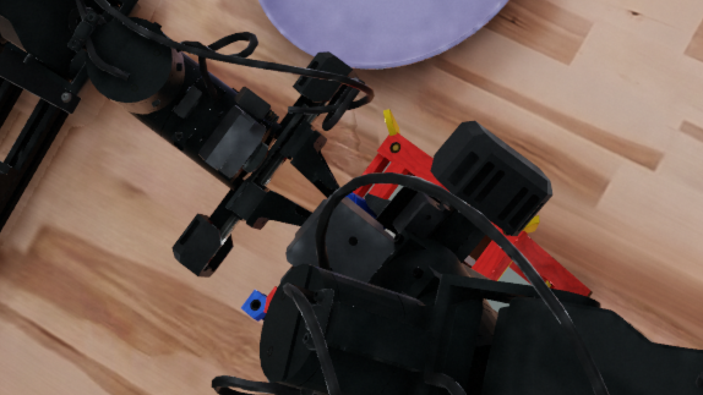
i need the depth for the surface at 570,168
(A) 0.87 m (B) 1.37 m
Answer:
B
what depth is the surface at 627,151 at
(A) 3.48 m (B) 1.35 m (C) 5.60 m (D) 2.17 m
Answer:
B
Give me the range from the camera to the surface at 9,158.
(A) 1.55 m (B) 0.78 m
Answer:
A
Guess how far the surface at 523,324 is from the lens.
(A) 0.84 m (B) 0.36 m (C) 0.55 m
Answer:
A
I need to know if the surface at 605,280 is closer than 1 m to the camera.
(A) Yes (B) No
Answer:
B
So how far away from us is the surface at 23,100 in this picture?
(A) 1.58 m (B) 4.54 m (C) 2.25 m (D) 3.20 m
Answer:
A
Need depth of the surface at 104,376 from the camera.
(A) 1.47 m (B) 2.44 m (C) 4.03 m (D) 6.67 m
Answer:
A
